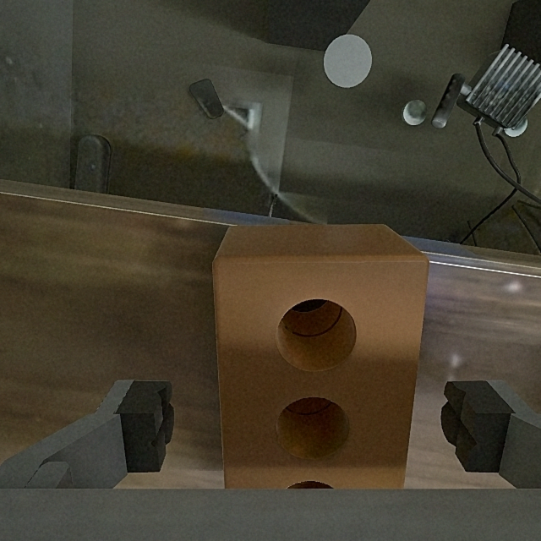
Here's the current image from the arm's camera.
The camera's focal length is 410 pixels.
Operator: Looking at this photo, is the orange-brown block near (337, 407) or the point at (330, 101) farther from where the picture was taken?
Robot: the point at (330, 101)
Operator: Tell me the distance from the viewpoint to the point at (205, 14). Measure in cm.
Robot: 87.7 cm
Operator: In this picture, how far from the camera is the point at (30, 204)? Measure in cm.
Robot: 13.3 cm
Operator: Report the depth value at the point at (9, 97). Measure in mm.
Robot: 717 mm
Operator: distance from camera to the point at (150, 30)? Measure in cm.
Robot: 88.6 cm
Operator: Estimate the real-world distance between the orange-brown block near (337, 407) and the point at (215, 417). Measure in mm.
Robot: 53 mm
